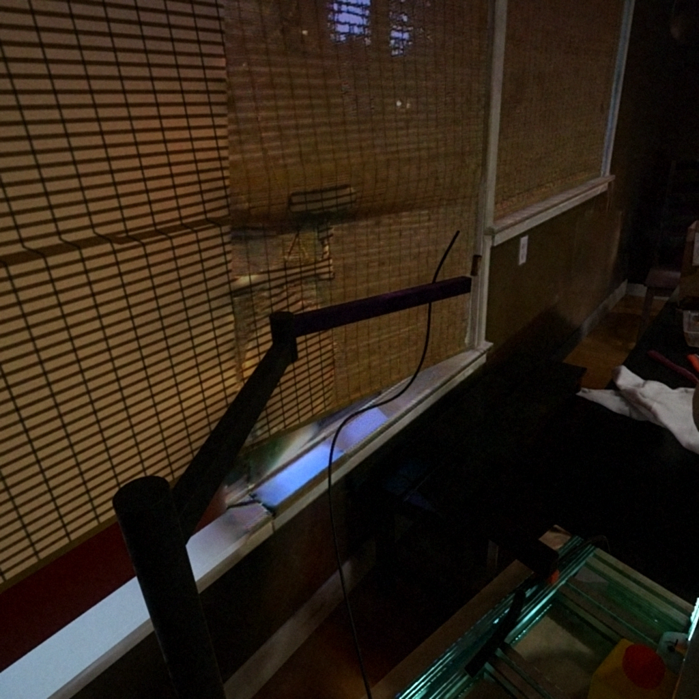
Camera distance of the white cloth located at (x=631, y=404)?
The white cloth located at (x=631, y=404) sits about 1.107 meters away.
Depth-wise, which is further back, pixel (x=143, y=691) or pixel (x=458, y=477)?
Pixel (x=458, y=477), I'd say.
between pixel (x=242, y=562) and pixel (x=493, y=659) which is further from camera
pixel (x=242, y=562)
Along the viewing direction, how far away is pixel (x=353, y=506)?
The depth is 1.521 meters.
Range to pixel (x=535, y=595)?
I'd estimate 0.667 meters.
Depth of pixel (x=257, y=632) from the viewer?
Approximately 1.295 meters.
